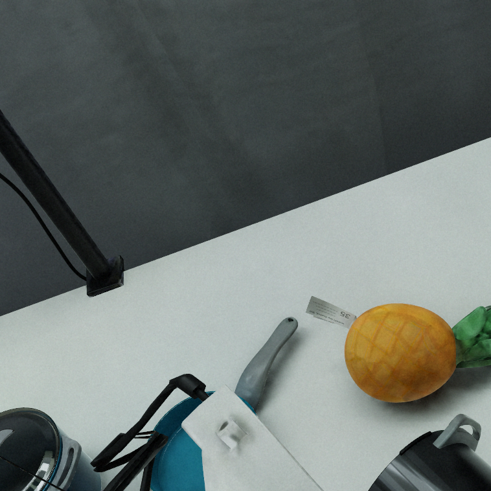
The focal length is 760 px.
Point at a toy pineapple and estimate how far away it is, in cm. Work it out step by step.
Position in the image: (387, 365)
Opposite edges: (426, 309), (426, 396)
Size in the image = 396 − 309 = 87 px
True size ≈ 7.6 cm
Depth = focal length × true size / size in the image = 760 × 7.6 / 87 = 66.4 cm
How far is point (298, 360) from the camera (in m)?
0.76
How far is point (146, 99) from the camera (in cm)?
131.4
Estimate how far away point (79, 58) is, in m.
1.22
